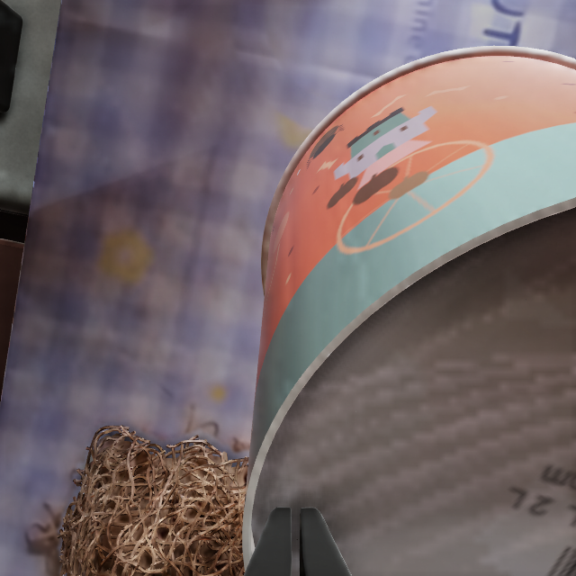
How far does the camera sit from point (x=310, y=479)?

Its depth is about 9.5 cm.

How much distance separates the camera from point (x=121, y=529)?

Around 31.9 cm.

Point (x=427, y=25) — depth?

Close to 33.8 cm.

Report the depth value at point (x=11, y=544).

The depth is 37.4 cm.

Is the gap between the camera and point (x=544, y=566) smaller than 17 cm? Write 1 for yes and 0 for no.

1

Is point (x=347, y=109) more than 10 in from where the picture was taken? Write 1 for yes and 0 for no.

0

